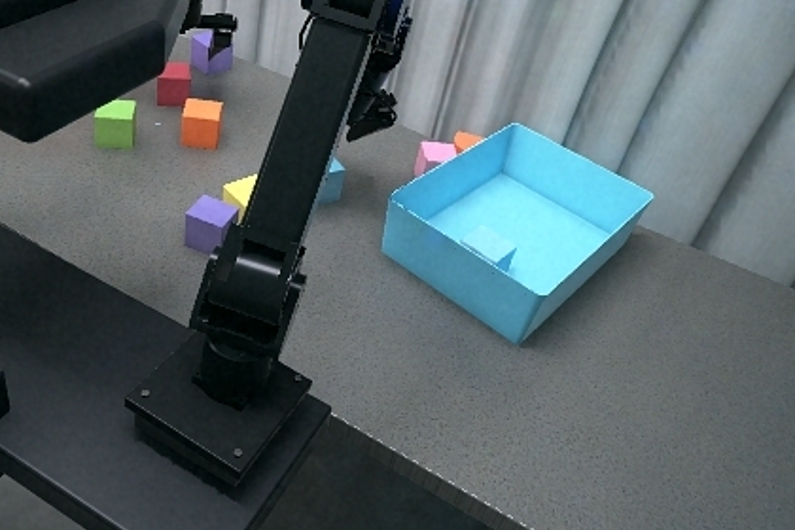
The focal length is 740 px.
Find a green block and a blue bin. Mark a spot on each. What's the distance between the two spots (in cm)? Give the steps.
Green block: pixel (112, 123), depth ≈ 113.5 cm
Blue bin: pixel (547, 203), depth ≈ 120.8 cm
Difference in the image plane ≈ 69.7 cm
Depth difference = 120.8 − 113.5 = 7.3 cm
Straight-line distance = √(difference in the image plane² + depth difference²) = √(69.7² + 7.3²) = 70.1 cm
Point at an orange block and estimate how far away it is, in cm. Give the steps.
Location: (199, 131)
Edge pixels: (199, 147), (203, 100)
Size in the image = √((203 − 199)² + (147 − 100)²) = 47 px
Physical size ≈ 7.6 cm
Distance = focal length × physical size ÷ size in the image = 740 × 7.6 ÷ 47 = 119.7 cm
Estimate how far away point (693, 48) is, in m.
1.080
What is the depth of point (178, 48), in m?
1.465
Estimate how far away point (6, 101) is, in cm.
53.2
